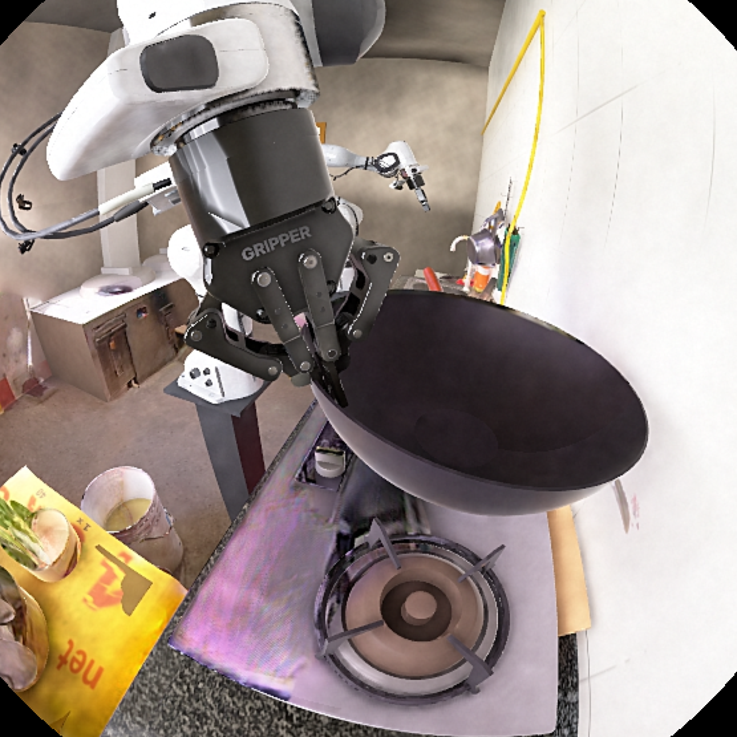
Need depth of the black pan located at <456, 428> from the camera. Use centimetres. Use a full sentence.
=> Looking through the camera, the black pan located at <456, 428> is about 33.4 cm away.
In three-dimensional space, how far apart are the point at <238, 120> and the yellow sheet located at <138, 587>, in centimetres? Use a full sentence.
=> From the point at <238, 120> to the yellow sheet located at <138, 587> it is 80.6 cm.
Farther one, the yellow sheet located at <138, 587> or the point at <377, 356>? Use a full sentence.
=> Of the yellow sheet located at <138, 587> and the point at <377, 356>, the more remote from the camera is the yellow sheet located at <138, 587>.
From where the camera sits, does the point at <238, 120> lie nearer than the point at <292, 550>? Answer yes or no.
=> yes
How far apart are the point at <222, 206> and the black pan located at <456, 428> in real space, point to point, in centimetres? Reply in plain English.
=> Straight-line distance, the point at <222, 206> to the black pan located at <456, 428>: 29.4 cm.
